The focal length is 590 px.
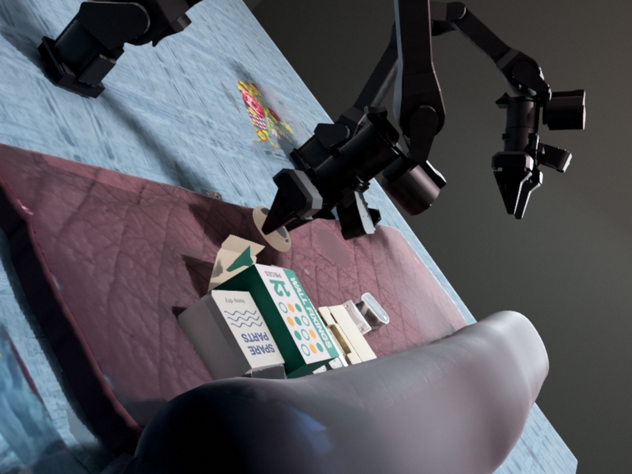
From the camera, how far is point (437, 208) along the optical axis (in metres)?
2.713

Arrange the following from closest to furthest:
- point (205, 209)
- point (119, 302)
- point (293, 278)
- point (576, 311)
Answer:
point (119, 302)
point (293, 278)
point (205, 209)
point (576, 311)

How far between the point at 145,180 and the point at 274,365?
0.287 m

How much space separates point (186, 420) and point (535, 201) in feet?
8.006

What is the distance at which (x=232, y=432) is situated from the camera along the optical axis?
0.308 metres

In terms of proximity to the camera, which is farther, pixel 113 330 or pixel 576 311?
pixel 576 311

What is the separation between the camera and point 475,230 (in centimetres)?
263.0

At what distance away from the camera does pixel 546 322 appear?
2.473 metres

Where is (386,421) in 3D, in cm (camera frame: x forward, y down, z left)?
(43.9, 13.7, -5.2)

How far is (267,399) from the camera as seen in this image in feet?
1.083

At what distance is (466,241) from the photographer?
2.644 metres

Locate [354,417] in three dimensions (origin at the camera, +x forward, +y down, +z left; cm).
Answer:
(39.3, 12.0, -2.6)

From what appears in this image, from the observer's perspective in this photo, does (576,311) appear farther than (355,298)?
Yes

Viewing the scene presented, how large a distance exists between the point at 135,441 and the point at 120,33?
45.4 cm

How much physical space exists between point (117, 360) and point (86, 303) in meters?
0.050

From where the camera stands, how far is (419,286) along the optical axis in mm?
1276

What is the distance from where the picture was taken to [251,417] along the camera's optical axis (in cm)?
31.4
